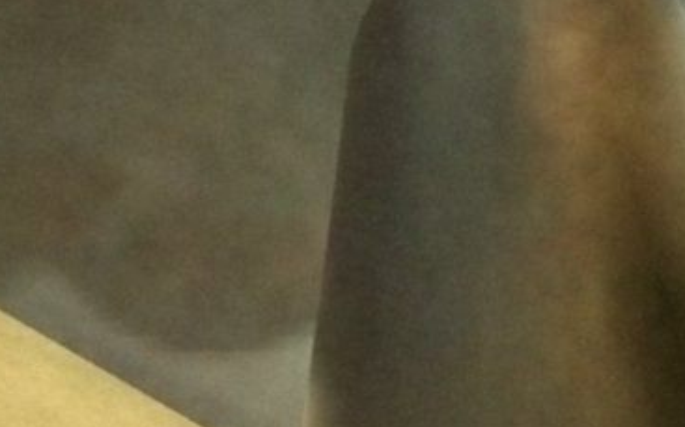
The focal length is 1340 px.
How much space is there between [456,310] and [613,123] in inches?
1.83

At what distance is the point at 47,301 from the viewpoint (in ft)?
1.222

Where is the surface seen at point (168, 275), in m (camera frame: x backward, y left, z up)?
(-0.366, 0.048, -0.017)

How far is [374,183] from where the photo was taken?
20.0 centimetres

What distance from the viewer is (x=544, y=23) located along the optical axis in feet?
0.717

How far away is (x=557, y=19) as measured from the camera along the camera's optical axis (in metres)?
0.220

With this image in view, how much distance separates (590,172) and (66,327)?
0.768 ft

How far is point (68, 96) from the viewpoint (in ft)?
1.124

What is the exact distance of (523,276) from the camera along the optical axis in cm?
15.5

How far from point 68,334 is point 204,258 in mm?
48

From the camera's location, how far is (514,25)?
0.219 metres

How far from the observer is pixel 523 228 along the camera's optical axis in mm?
164

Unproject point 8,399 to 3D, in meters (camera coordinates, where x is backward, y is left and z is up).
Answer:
(-0.418, 0.105, -0.059)

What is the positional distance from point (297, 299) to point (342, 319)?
19.1cm

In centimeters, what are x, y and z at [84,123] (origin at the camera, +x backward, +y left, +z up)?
(-34.6, 6.6, 2.3)

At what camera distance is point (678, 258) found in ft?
0.512
